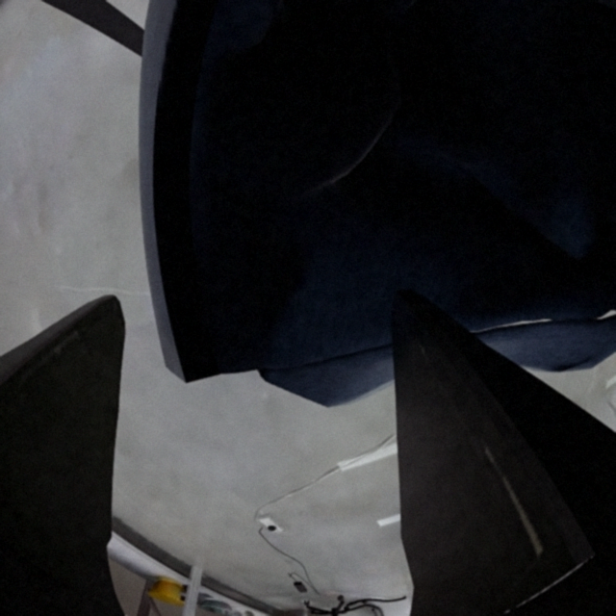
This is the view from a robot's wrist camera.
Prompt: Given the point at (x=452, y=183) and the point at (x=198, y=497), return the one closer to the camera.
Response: The point at (x=452, y=183).

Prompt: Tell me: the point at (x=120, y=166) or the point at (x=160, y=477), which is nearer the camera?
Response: The point at (x=120, y=166).

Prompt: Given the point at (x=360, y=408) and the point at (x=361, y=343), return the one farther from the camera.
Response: The point at (x=360, y=408).

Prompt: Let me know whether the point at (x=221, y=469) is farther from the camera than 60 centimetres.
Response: Yep.

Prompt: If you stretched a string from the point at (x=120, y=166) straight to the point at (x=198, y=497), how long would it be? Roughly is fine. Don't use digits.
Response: One hundred forty-three centimetres.

